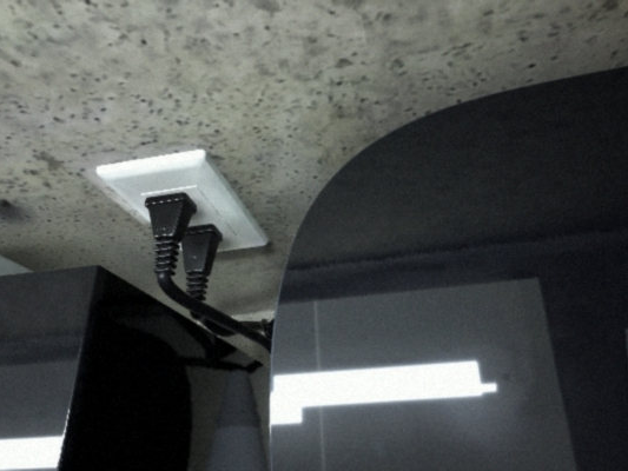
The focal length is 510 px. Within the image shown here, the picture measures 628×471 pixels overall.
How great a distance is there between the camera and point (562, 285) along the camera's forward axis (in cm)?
15.6

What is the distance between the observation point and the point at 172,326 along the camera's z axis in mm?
283

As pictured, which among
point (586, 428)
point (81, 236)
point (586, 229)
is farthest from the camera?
point (81, 236)

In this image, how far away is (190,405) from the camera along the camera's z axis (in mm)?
292

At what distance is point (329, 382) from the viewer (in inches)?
6.37

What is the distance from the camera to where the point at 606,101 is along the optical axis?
0.175 metres

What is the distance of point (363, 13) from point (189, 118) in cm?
9.5

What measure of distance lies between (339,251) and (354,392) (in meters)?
0.047

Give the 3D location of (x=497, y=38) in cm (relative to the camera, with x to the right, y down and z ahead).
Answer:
(7.3, -7.8, 20.2)

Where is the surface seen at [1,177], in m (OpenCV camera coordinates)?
(-0.169, -0.031, 0.277)

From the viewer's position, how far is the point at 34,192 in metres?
0.292

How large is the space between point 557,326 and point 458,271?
0.033 metres

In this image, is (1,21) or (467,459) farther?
(1,21)

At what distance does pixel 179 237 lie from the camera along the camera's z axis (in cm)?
28.4

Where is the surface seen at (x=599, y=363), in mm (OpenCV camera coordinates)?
(82, 37, 146)

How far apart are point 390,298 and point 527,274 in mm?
43

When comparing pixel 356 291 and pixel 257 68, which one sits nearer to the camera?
pixel 356 291

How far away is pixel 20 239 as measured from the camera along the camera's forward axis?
0.344 m

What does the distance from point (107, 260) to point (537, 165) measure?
0.312 m

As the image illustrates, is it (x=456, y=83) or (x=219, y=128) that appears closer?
(x=456, y=83)

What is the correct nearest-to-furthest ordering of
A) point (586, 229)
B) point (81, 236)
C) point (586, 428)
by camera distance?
point (586, 428), point (586, 229), point (81, 236)

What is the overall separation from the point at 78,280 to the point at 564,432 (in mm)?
195

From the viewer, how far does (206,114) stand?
237 millimetres
